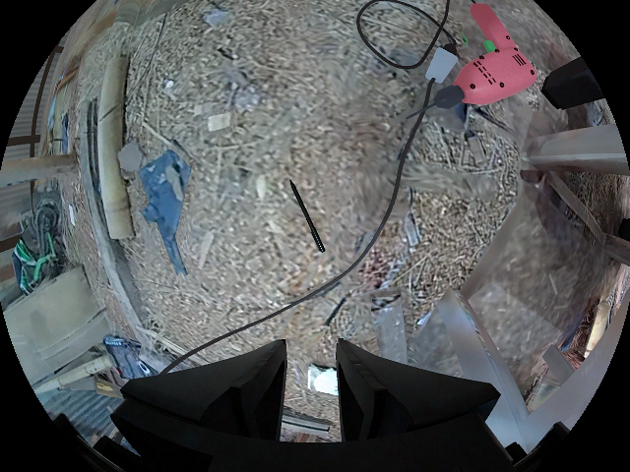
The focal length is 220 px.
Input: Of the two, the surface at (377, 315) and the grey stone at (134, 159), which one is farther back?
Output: the grey stone at (134, 159)
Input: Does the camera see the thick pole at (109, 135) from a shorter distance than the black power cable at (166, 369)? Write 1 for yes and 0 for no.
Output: 0
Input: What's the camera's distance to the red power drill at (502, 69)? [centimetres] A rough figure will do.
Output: roughly 17 centimeters
